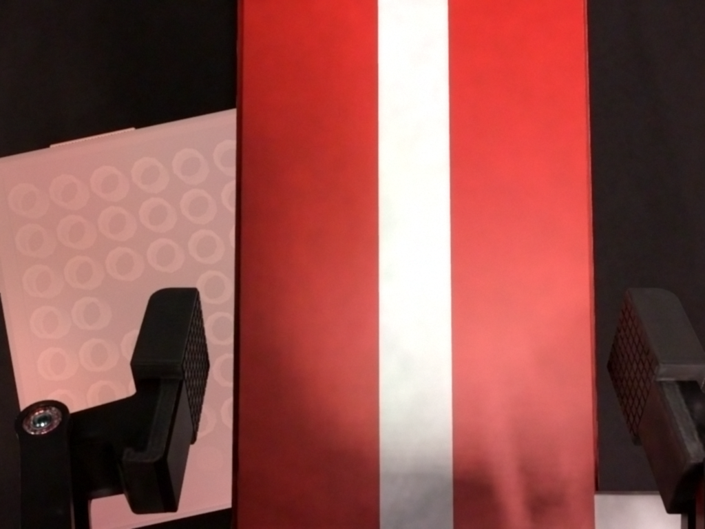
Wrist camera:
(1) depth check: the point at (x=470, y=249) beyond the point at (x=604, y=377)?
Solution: No
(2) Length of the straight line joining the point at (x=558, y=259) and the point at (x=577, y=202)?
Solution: Roughly 1 centimetre
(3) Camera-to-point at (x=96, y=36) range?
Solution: Roughly 24 centimetres
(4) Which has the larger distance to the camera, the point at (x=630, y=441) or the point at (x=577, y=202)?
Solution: The point at (x=630, y=441)
